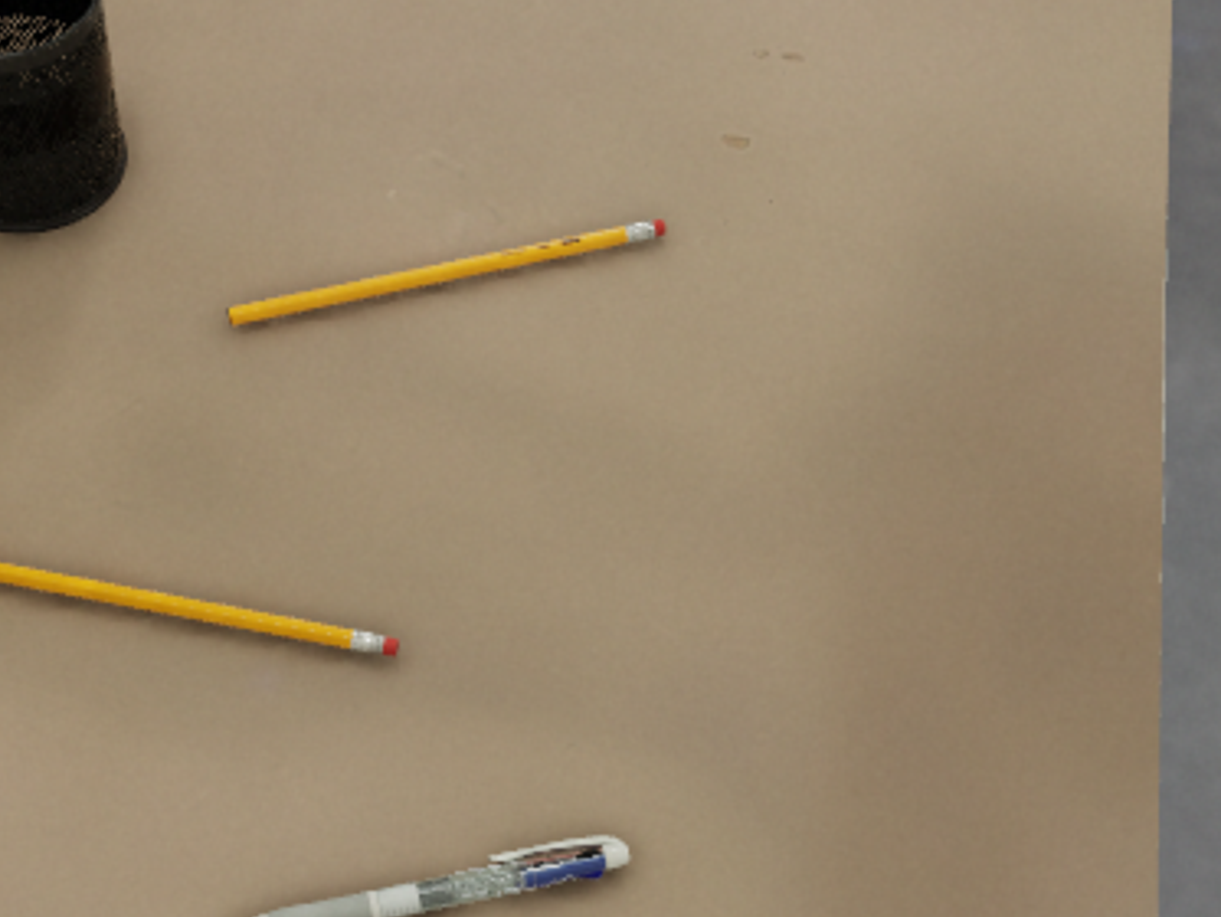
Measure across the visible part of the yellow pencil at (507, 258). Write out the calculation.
Physical size ≈ 18.5 cm
Edges: (229, 317), (664, 226)
Size in pixels = √((664 - 229)² + (317 - 226)²) = 444 px
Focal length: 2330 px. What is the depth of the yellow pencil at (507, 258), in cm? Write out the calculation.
Depth = focal length · physical size / size in pixels = 2330 · 18.5 / 444 = 97.1 cm
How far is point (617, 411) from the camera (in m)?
0.93
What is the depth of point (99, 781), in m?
0.83
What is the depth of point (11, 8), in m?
0.96
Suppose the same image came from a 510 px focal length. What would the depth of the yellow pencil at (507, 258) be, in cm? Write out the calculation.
Depth = focal length · physical size / size in pixels = 510 · 18.5 / 444 = 21.2 cm
